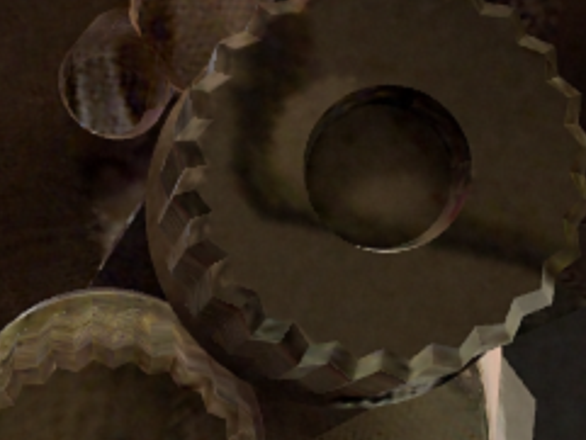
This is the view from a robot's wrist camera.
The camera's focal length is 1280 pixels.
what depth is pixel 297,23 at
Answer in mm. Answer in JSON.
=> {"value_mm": 78}
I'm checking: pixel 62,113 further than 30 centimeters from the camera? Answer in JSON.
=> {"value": false}
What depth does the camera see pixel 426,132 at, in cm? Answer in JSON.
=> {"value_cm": 8.2}
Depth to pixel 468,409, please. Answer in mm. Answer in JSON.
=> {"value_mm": 186}
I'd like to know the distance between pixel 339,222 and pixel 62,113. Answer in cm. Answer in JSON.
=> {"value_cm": 7.7}
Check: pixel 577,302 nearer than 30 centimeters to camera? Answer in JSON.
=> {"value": true}
